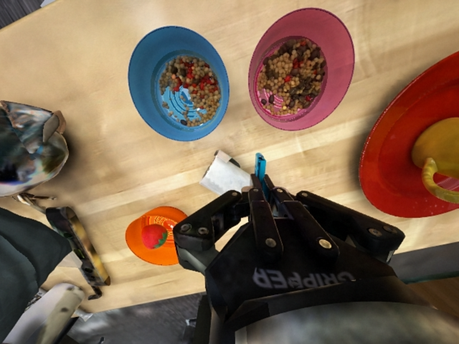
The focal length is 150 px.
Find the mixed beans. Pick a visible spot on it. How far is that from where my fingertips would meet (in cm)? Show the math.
Where the fingertips would meet: pixel (258, 181), depth ≈ 16.8 cm
Mixed beans: pixel (286, 85), depth ≈ 20.3 cm
Forward = object depth - fingertip depth = 20.3 - 16.8 = 3.5 cm
Right of the fingertips ≈ 4.7 cm
Down from the fingertips ≈ -13.2 cm
Distance = √(forward² + right² + down²) = √(3.5² + 4.7² + (-13.2)²) = 14.4 cm
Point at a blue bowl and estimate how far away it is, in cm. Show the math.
Position in the image: (140, 85)
Edge pixels: (128, 83), (228, 83)
Apparent span = 228 - 128 = 100 px
Real span ≈ 12.0 cm
Depth = focal length × real span / apparent span = 150 × 12.0 / 100 = 18.0 cm
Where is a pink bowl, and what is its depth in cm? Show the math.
Position in the image: (337, 75)
Edge pixels: (256, 46), (347, 91)
Apparent span = √((347 - 256)² + (91 - 46)²) = 102 px
Real span ≈ 12.0 cm
Depth = focal length × real span / apparent span = 150 × 12.0 / 102 = 17.6 cm
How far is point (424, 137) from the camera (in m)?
0.22
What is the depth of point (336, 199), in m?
0.28
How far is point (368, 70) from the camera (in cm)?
20.4
